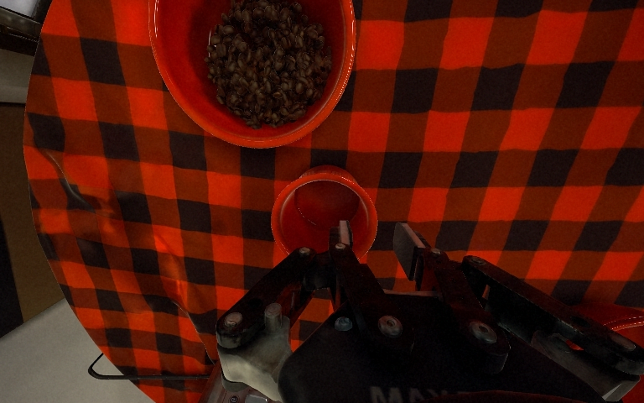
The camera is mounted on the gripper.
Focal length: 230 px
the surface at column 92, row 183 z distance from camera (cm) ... 28
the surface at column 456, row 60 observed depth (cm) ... 23
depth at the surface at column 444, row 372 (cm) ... 6
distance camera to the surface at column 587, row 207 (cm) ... 26
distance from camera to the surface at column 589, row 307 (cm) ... 28
